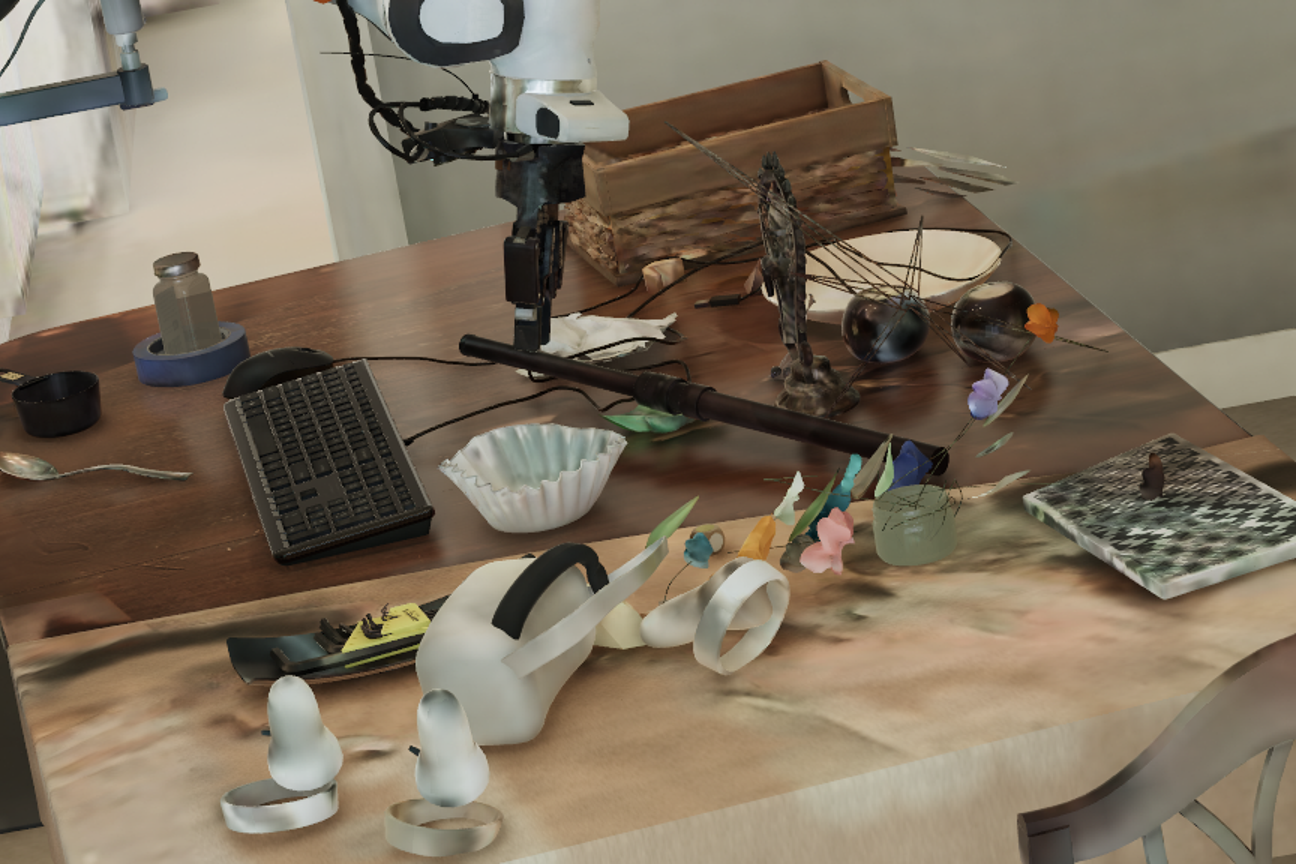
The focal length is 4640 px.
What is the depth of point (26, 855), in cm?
535.3
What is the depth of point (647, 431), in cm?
400.7
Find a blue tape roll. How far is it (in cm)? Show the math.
Location: (219, 354)
Opposite edges: (136, 366), (248, 344)
Size in the image = √((248 - 136)² + (366 - 344)²) = 114 px
True size ≈ 10.8 cm
Distance from the camera = focal length × true size / size in the image = 4640 × 10.8 / 114 = 439.6 cm
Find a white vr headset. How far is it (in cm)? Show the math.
Location: (500, 659)
Opposite edges: (474, 570), (589, 653)
Size in the image = √((589 - 474)² + (653 - 570)²) = 142 px
True size ≈ 10.7 cm
Distance from the camera = focal length × true size / size in the image = 4640 × 10.7 / 142 = 349.6 cm
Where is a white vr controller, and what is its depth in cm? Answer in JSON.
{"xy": [294, 737], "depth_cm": 330.4}
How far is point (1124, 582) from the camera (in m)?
3.497
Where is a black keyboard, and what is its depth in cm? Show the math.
Location: (314, 450)
Opposite edges: (250, 490), (413, 440)
Size in the image = √((413 - 250)² + (490 - 440)²) = 170 px
True size ≈ 15.6 cm
Distance from the camera = focal length × true size / size in the image = 4640 × 15.6 / 170 = 425.8 cm
